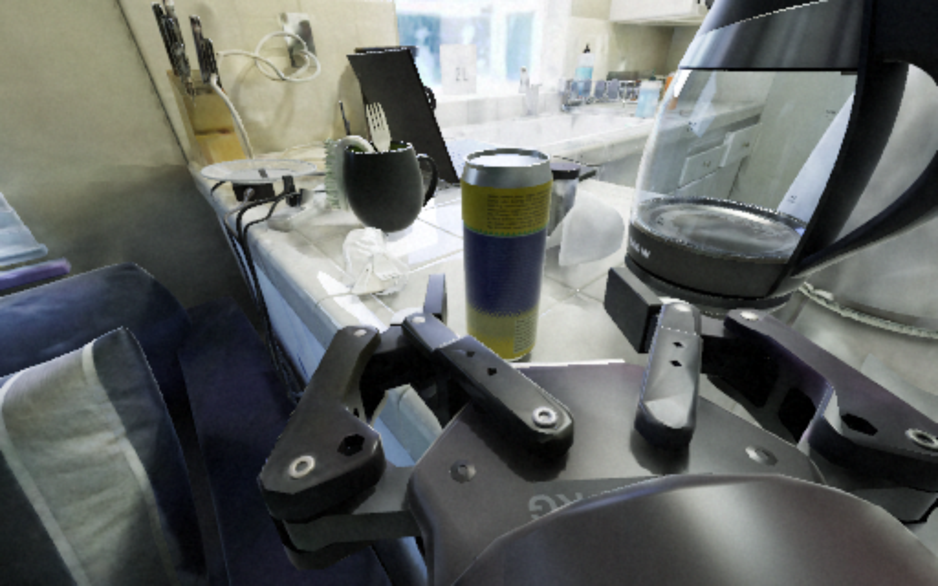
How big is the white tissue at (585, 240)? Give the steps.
True size ≈ 6.8 cm
Endpoints: (568, 265), (611, 205)
Apparent size = sqrt((611 - 568)^2 + (265 - 205)^2) = 74 px
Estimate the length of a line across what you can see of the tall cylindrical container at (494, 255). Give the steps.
True size ≈ 5.3 cm
Endpoints: (463, 255), (545, 255)
Apparent size = 545 - 463 = 82 px
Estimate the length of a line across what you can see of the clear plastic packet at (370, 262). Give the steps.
True size ≈ 6.7 cm
Endpoints: (346, 261), (406, 264)
Apparent size = sqrt((406 - 346)^2 + (264 - 261)^2) = 60 px
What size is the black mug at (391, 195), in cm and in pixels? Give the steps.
True size ≈ 13.0 cm
Endpoints: (391, 141), (391, 232)
Apparent size = 232 - 141 = 91 px
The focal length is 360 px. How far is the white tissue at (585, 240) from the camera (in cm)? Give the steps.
Distance = focal length * true size / apparent size = 360 * 6.8 / 74 = 33.1 cm
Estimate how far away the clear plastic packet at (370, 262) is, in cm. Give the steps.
Distance = focal length * true size / apparent size = 360 * 6.7 / 60 = 40.2 cm
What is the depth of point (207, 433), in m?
0.605
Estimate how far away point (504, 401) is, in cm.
7.8
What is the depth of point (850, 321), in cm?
30.6
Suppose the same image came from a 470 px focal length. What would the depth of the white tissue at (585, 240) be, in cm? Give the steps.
Distance = focal length * true size / apparent size = 470 * 6.8 / 74 = 43.2 cm
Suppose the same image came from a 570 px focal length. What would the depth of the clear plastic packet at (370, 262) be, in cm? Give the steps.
Distance = focal length * true size / apparent size = 570 * 6.7 / 60 = 63.6 cm
